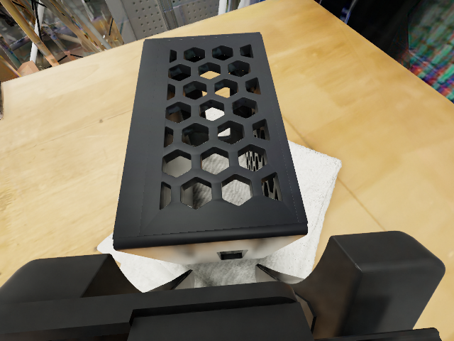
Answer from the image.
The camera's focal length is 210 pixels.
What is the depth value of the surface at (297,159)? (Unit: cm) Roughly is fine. Depth: 24 cm.
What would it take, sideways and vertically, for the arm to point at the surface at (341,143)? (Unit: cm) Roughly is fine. 16 cm right and 5 cm up should do it.
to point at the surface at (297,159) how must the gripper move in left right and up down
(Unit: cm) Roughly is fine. About 9 cm right and 4 cm up.
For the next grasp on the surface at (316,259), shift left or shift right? Confirmed: right.
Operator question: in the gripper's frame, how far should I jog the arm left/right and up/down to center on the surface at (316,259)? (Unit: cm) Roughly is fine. To center the surface at (316,259) on the tool axis, the gripper moves 9 cm right and 4 cm down.
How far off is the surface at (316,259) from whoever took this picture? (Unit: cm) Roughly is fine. It's roughly 21 cm from the lens.
